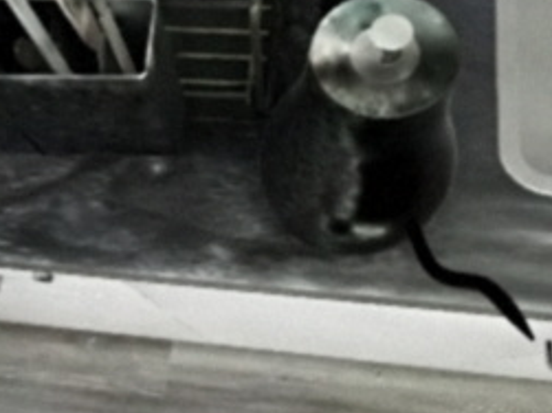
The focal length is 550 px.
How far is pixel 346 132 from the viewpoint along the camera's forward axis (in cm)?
31.1

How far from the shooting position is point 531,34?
0.683m

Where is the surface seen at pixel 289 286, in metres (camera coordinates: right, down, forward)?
(0.006, 0.064, 0.424)

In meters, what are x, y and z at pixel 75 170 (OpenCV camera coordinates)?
(-0.175, -0.029, 0.459)

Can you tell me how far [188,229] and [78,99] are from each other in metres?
0.149

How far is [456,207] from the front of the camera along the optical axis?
0.444m

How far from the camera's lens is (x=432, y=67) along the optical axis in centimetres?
29.8

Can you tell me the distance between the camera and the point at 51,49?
0.328m

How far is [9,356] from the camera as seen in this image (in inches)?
48.94

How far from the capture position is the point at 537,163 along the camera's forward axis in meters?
0.628

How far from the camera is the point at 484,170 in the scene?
0.454m
